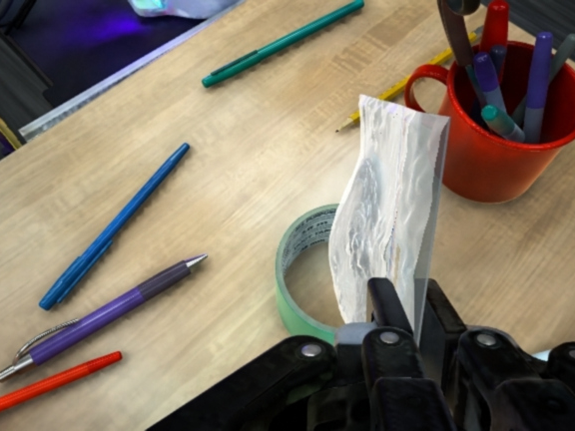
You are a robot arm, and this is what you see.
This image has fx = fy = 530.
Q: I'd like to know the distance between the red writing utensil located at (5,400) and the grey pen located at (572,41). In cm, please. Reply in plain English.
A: Measured point to point, the red writing utensil located at (5,400) and the grey pen located at (572,41) are 40.2 centimetres apart.
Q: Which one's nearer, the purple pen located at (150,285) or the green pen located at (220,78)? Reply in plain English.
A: Of the purple pen located at (150,285) and the green pen located at (220,78), the one in front from the camera's view is the purple pen.
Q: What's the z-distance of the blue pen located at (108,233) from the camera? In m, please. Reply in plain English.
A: The blue pen located at (108,233) lies at roughly 0.361 metres from the camera.
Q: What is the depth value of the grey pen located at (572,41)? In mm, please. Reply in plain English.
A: The distance from the camera to the grey pen located at (572,41) is 319 millimetres.
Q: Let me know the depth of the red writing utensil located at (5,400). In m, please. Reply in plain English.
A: The distance between the lens and the red writing utensil located at (5,400) is 0.310 metres.
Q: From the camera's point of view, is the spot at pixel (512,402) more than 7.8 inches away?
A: No.
